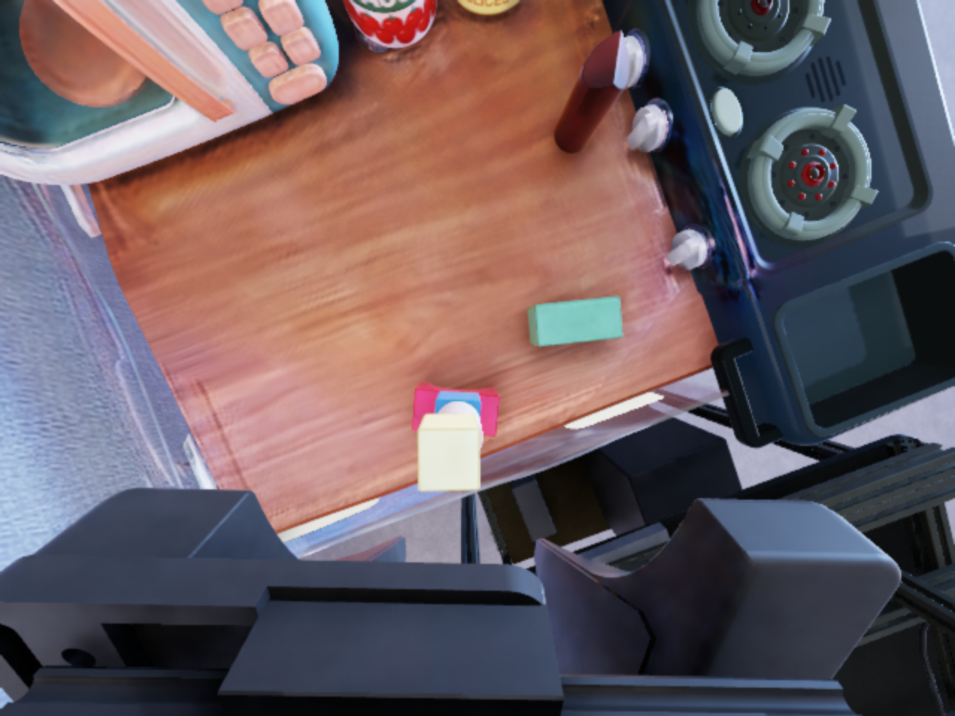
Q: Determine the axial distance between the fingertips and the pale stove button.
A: 16.7 centimeters.
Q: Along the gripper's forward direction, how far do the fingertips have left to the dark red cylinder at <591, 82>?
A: 13.9 centimeters.
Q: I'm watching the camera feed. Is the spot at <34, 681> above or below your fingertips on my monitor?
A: Below.
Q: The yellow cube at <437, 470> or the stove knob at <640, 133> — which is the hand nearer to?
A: The yellow cube.
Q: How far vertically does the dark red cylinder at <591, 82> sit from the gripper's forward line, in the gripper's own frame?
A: Up: 20.0 centimeters.
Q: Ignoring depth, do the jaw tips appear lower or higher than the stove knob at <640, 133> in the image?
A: Lower.
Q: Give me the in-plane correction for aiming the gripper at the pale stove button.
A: Right: 16.4 centimeters and up: 19.2 centimeters.
